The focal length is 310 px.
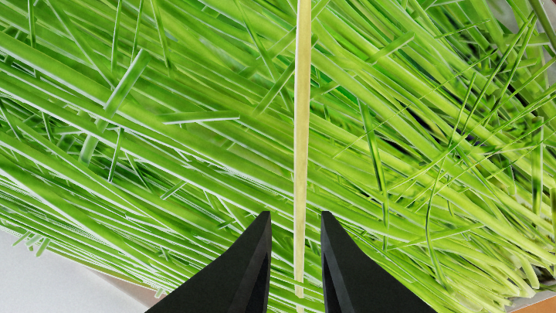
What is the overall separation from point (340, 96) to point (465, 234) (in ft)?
0.304

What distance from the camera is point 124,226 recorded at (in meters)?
0.141

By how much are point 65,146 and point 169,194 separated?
4.1 cm

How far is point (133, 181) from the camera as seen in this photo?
0.428 feet

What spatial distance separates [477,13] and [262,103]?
79 millimetres

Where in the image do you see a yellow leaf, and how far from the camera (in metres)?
[305,4], 0.072 metres

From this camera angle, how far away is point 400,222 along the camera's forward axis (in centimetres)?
13.2

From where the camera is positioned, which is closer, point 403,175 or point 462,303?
point 403,175

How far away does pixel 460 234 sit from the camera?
144mm

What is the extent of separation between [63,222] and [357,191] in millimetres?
146

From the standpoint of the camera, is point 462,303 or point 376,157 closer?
point 376,157

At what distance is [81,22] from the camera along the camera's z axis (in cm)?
9.6

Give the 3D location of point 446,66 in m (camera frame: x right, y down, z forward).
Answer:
(0.061, -0.032, 0.112)

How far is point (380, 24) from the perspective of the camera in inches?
4.36

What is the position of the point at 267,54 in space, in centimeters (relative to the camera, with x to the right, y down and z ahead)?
(-0.3, -3.2, 10.1)

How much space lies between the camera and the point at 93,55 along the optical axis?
0.302ft

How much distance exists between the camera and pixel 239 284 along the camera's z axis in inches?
2.59

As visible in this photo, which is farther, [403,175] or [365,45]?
[403,175]
